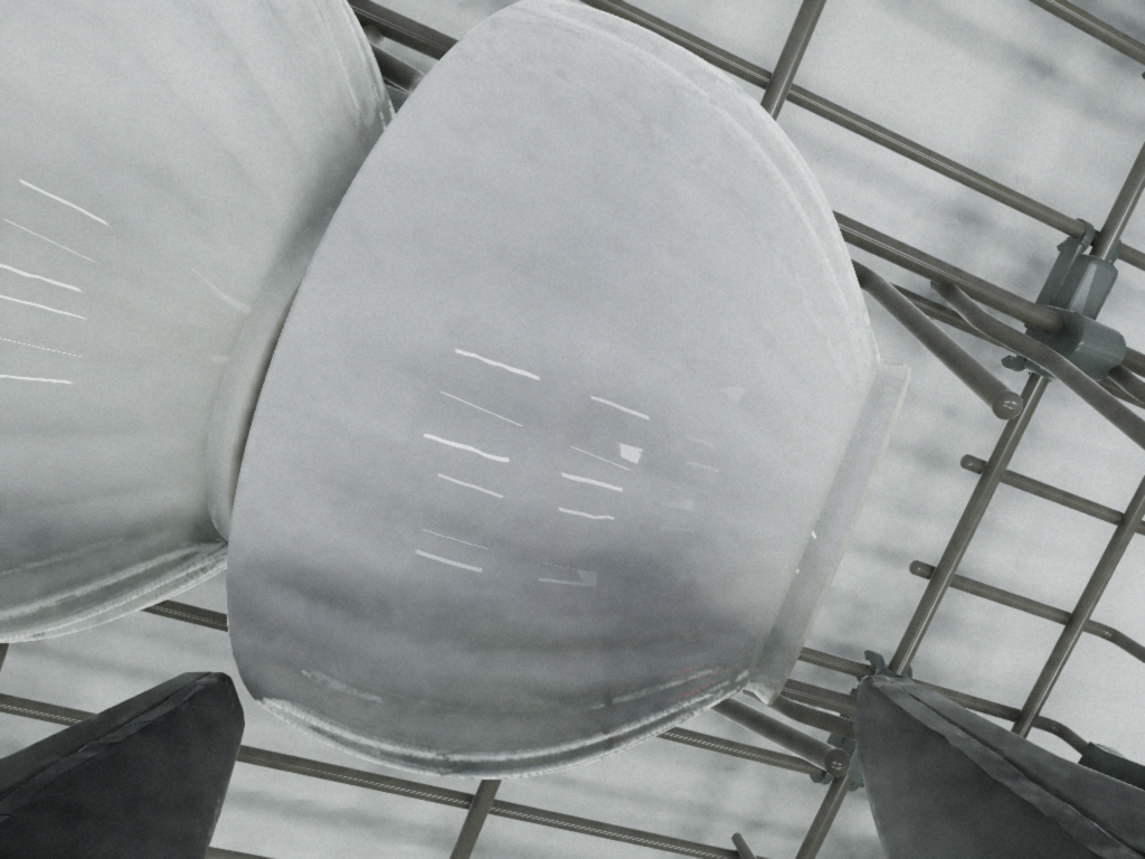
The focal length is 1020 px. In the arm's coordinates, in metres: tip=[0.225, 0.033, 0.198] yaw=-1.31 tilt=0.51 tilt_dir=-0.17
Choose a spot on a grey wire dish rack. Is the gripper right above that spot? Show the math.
Grey wire dish rack: pixel (1077, 284)
Going straight down, the gripper lands at: (447, 435)
Error right in the image ≈ 0.140 m
Error up in the image ≈ 0.035 m
Image right, in the arm's axes = (cos(yaw), sin(yaw)) = (cos(-1.31), sin(-1.31)) = (0.258, -0.966)
Image up, in the arm's axes = (-sin(yaw), cos(yaw)) = (0.966, 0.258)
Move = error right × image right + error up × image up = 0.140 × (0.258, -0.966) + 0.035 × (0.966, 0.258) = (0.070, -0.126) m
Goal = tip + move = (0.225, 0.033) + (0.070, -0.126) = (0.295, -0.093) m
Distance to move = √(0.070² + (-0.126)²) = 0.144 m
Lined up (within 0.02 m)? 0.144 ≥ 0.02, so no
